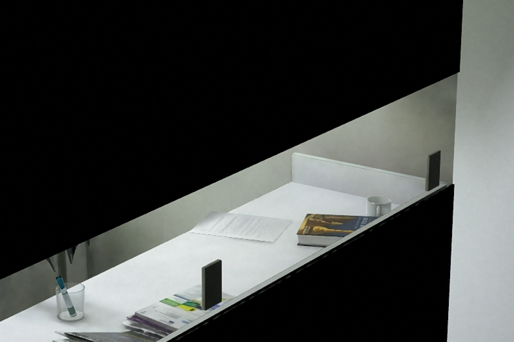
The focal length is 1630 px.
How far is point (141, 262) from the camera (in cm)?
494.5
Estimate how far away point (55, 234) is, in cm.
366.3
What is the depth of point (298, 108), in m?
4.420
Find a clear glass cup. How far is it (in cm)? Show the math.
Pixel: (75, 299)
Edges: (56, 302), (85, 302)
Size in pixels = 85 − 56 = 29 px
True size ≈ 7.8 cm
Depth = focal length × true size ÷ size in pixels = 1630 × 7.8 ÷ 29 = 438.4 cm
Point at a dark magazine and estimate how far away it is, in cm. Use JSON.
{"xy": [119, 339], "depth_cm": 423.3}
